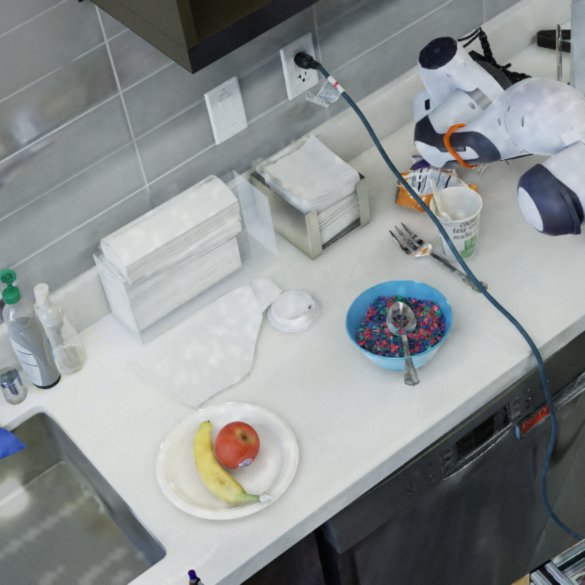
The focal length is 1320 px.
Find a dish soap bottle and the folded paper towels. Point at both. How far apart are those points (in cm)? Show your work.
Dish soap bottle: at (23, 327), depth ≈ 219.1 cm
Folded paper towels: at (139, 240), depth ≈ 222.8 cm
Offset across the image ≈ 24.1 cm
Depth offset = 222.8 - 219.1 = 3.7 cm
Distance = √(offset across the image² + depth offset²) = √(24.1² + 3.7²) = 24.4 cm
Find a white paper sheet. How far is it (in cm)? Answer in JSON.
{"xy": [196, 369], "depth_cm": 226.3}
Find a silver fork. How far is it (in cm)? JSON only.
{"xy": [423, 250], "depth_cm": 235.4}
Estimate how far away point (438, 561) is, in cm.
236.0
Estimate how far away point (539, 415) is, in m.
2.28
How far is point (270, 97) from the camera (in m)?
2.38
